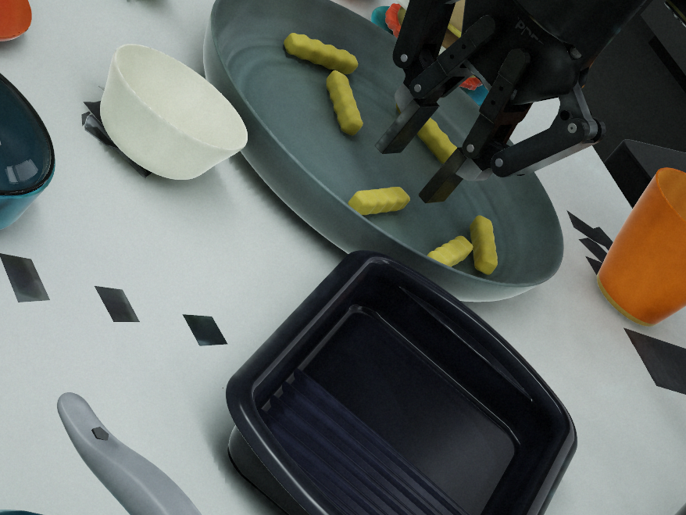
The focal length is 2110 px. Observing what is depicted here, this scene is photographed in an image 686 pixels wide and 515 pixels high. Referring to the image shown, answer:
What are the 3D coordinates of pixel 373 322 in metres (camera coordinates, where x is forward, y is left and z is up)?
(1.101, -0.016, -0.034)

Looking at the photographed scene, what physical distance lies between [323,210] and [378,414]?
0.129 m

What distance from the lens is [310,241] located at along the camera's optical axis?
113.0cm

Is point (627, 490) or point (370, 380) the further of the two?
point (627, 490)

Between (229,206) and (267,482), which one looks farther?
(229,206)

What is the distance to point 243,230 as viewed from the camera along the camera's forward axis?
3.586 feet

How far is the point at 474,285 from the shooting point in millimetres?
1138

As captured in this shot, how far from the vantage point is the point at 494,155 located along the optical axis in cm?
112.9

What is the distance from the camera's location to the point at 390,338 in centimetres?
109.8

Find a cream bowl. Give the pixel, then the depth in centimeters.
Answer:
(197, 126), 110.6 centimeters

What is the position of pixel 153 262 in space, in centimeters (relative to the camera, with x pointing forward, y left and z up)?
(101.4, 9.1, -0.2)

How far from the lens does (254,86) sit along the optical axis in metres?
1.206

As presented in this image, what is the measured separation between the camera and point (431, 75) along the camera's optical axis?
114.7 cm

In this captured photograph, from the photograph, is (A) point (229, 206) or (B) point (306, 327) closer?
(B) point (306, 327)

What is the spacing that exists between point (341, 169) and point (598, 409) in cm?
20.0

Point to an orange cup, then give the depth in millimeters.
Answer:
(642, 261), 1291 millimeters

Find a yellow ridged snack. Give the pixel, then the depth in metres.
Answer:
[364,198], 1.157 metres

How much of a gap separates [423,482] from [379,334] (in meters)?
0.110

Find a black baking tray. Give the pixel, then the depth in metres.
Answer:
(362,448), 0.997 metres

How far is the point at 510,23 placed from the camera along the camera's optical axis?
3.673ft

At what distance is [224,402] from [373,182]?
28.1 centimetres
